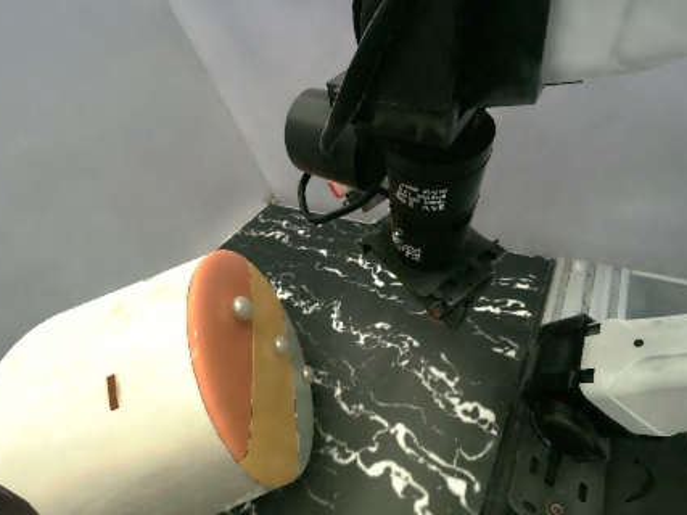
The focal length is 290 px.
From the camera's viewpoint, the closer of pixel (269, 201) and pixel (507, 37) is pixel (507, 37).
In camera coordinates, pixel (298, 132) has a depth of 17.8cm.
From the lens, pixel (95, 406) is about 20.6cm away.
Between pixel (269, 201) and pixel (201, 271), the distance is 67.8cm.
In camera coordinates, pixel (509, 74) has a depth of 8.8cm.
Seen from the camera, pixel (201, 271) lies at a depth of 25.2cm.
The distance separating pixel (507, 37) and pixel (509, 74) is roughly 1.0cm.
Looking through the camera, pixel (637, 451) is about 26.3cm away.
